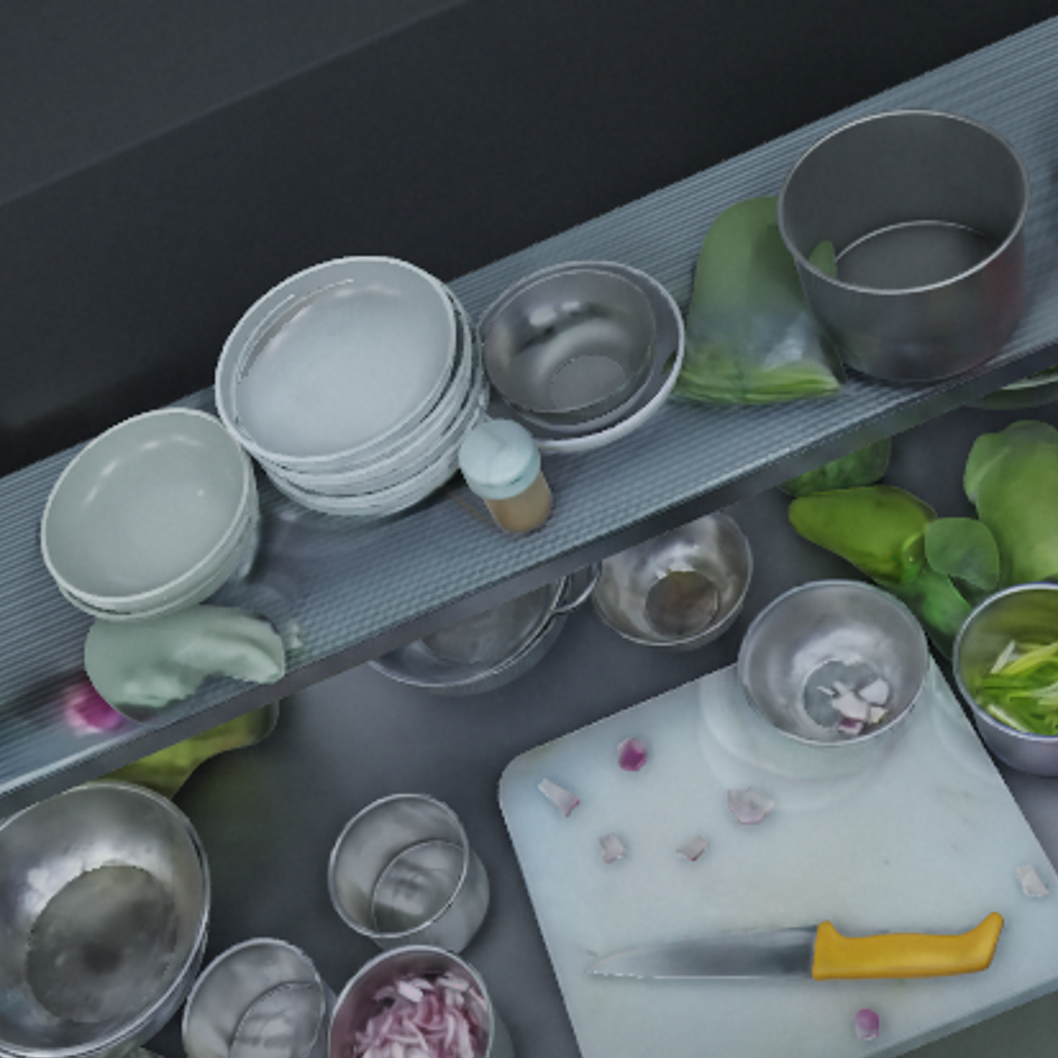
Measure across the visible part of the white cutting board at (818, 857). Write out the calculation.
Actual size ≈ 39.5 cm
Opposite edges: (553, 968), (1003, 781)
Size in pixels = sqrt((1003 - 553)^2 + (968 - 781)^2) = 487 px
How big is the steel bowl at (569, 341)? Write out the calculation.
Actual size ≈ 13.1 cm
Opposite edges: (513, 409), (636, 286)
Size in pixels = sqrt((636 - 513)^2 + (409 - 286)^2) = 174 px
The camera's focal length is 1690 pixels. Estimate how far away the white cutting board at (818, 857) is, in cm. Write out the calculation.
Distance = focal length * actual size / size in pixels = 1690 * 39.5 / 487 = 137.1 cm
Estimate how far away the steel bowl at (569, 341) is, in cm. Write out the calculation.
Distance = focal length * actual size / size in pixels = 1690 * 13.1 / 174 = 127.2 cm
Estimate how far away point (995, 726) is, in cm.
132.6
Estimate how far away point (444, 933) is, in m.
1.40
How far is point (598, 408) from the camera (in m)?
1.17
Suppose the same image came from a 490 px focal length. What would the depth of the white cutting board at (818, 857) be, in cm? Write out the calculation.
Distance = focal length * actual size / size in pixels = 490 * 39.5 / 487 = 39.7 cm
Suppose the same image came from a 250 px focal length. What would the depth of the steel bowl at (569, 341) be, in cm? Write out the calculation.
Distance = focal length * actual size / size in pixels = 250 * 13.1 / 174 = 18.8 cm
